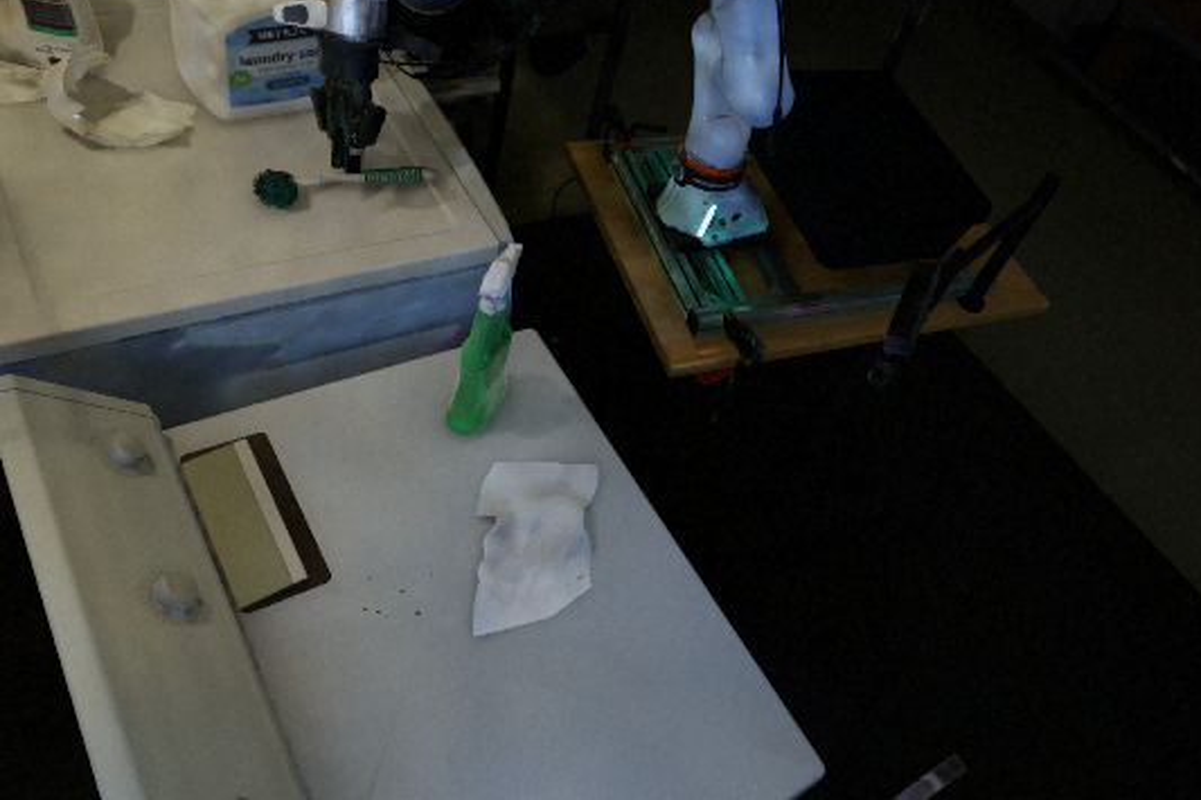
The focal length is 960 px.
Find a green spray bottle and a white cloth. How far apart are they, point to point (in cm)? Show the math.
Green spray bottle: at (490, 390), depth ≈ 124.6 cm
White cloth: at (537, 517), depth ≈ 119.6 cm
Offset across the image ≈ 17.1 cm
Depth offset = 124.6 - 119.6 = 5.0 cm
Total distance = sqrt(offset across the image^2 + depth offset^2) = sqrt(17.1^2 + 5.0^2) = 17.8 cm
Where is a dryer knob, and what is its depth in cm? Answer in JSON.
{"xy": [174, 602], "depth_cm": 91.0}
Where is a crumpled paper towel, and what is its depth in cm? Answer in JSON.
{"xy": [158, 120], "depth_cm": 134.7}
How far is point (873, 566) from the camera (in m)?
2.481
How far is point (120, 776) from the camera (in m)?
0.770
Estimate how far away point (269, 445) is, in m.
1.174
